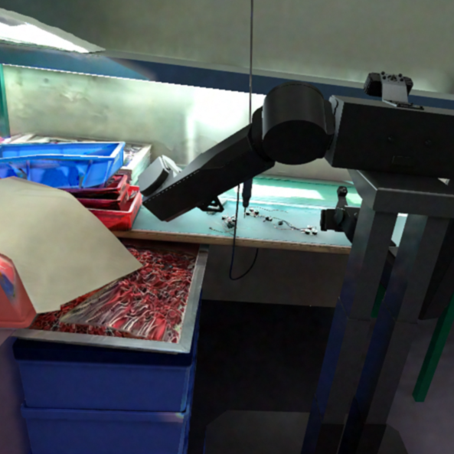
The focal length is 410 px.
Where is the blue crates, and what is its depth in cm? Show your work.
Location: (120, 379)
Opposite edges: (25, 396), (192, 396)
Span in pixels = 192 - 25 = 167 px
True span ≈ 38.0 cm
Depth = focal length * true span / span in pixels = 410 * 38.0 / 167 = 93.3 cm
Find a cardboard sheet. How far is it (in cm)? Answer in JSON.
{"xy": [37, 236], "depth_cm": 88.0}
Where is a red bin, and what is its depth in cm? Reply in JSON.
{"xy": [92, 204], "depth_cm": 121.7}
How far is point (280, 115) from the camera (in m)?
0.715
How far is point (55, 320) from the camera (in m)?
0.900
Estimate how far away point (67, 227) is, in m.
0.981
